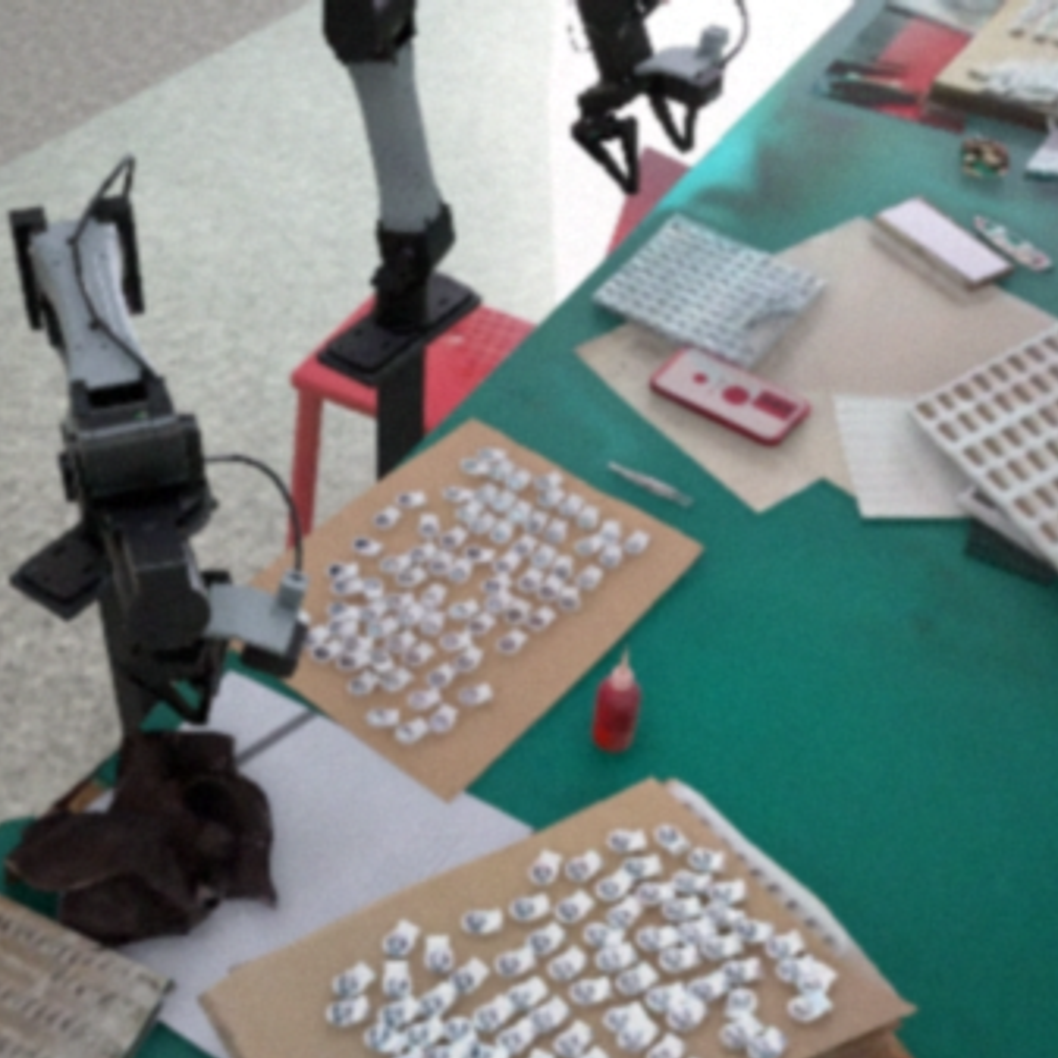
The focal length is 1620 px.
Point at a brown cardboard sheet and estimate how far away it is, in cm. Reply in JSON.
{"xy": [444, 758], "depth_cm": 145.0}
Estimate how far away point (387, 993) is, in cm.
116.5
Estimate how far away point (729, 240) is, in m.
1.968
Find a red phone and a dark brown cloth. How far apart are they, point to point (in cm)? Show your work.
Red phone: pixel (692, 381), depth ~ 180.1 cm
Dark brown cloth: pixel (158, 827), depth ~ 132.7 cm
Difference in the image plane ~ 65.5 cm
Depth difference = 180.1 - 132.7 = 47.4 cm
Total distance = sqrt(difference in the image plane**2 + depth difference**2) = sqrt(65.5**2 + 47.4**2) = 80.9 cm
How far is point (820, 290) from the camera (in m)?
1.922
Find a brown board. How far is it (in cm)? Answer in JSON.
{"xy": [4, 977], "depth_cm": 126.4}
